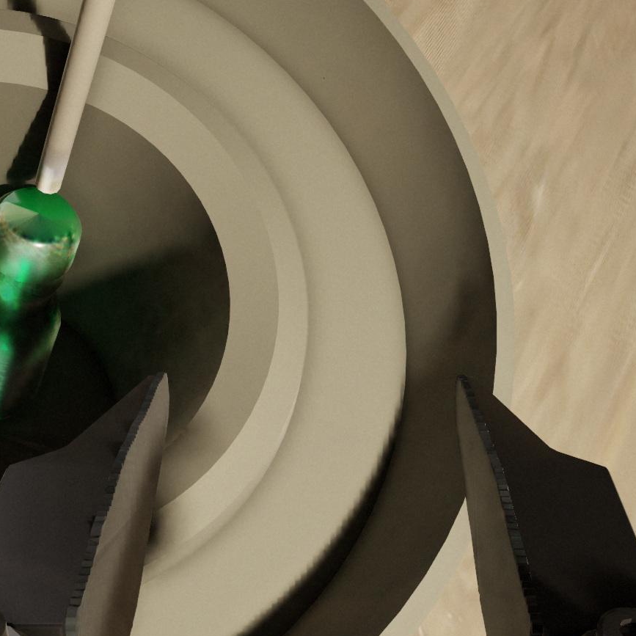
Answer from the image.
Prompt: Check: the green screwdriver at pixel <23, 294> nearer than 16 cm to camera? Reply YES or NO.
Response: NO.

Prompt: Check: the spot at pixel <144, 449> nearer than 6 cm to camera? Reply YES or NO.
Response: NO.

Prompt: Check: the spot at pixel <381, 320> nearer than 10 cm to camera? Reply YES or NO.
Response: NO.

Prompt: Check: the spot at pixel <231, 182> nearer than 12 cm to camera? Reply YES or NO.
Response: NO.

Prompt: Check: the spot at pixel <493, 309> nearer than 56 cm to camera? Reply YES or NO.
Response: YES.

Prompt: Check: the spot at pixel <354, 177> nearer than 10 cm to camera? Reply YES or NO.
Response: NO.

